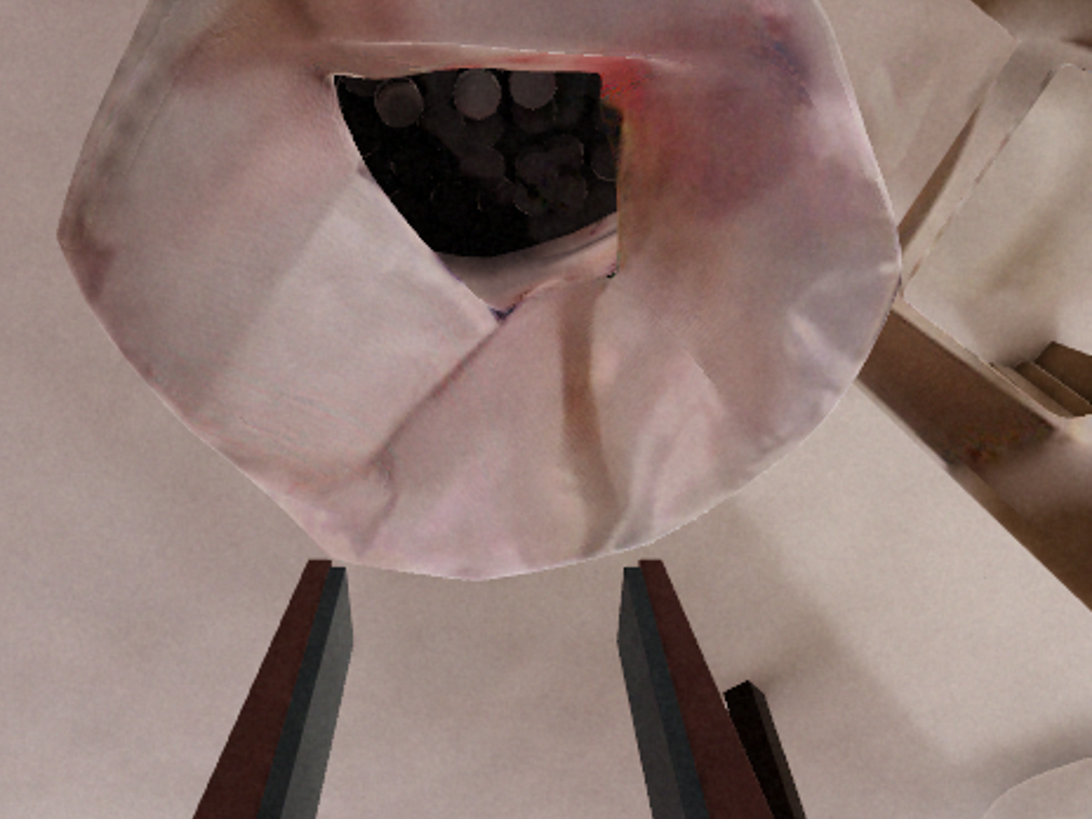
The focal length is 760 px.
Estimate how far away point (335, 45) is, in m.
0.34
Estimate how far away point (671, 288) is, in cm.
38.5
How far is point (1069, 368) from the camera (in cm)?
77.1
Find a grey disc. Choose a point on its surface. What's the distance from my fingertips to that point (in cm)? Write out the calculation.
Where the fingertips would meet: pixel (485, 594), depth ≈ 14.9 cm
Grey disc: pixel (389, 97), depth ≈ 53.1 cm
Forward = object depth - fingertip depth = 53.1 - 14.9 = 38.2 cm
Right of the fingertips ≈ -6.9 cm
Down from the fingertips ≈ -24.2 cm
Distance = sqrt(forward^2 + right^2 + down^2) = sqrt(38.2^2 + (-6.9)^2 + (-24.2)^2) = 45.7 cm
